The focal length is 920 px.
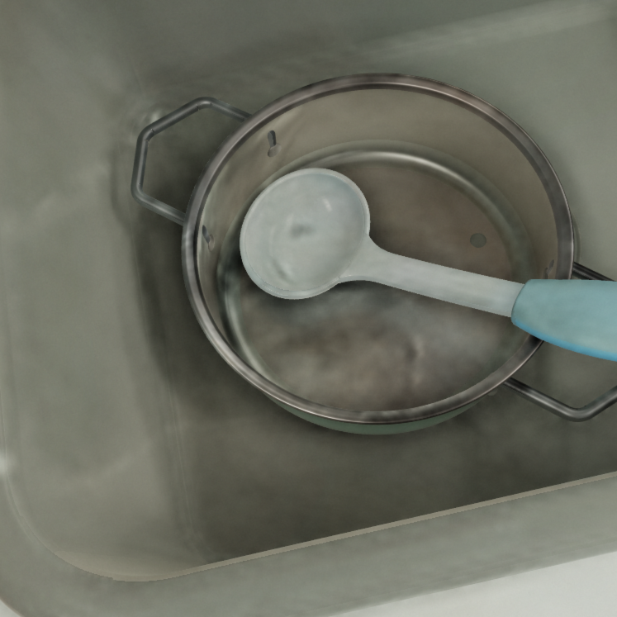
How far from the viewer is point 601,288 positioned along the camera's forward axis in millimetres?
210

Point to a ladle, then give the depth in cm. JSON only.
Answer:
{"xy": [311, 249], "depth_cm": 26.2}

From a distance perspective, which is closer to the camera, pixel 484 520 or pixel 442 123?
pixel 484 520

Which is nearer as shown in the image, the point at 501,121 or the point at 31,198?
the point at 31,198

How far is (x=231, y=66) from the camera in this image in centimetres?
28.4

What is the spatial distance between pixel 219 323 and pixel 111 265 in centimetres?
3.3

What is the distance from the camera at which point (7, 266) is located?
0.656ft

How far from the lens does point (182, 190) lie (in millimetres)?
277

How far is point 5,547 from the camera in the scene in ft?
0.552

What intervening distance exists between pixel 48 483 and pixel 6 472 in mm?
13

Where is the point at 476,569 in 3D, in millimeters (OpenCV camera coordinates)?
(30, 46, 162)

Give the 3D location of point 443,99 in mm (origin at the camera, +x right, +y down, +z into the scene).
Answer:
(36, -56, 249)

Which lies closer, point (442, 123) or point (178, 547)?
point (178, 547)

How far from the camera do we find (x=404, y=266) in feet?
0.789

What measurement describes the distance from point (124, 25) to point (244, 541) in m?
0.146

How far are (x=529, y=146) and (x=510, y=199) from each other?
23 millimetres

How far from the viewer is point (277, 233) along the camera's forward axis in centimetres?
26.1

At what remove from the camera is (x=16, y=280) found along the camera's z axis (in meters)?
0.202
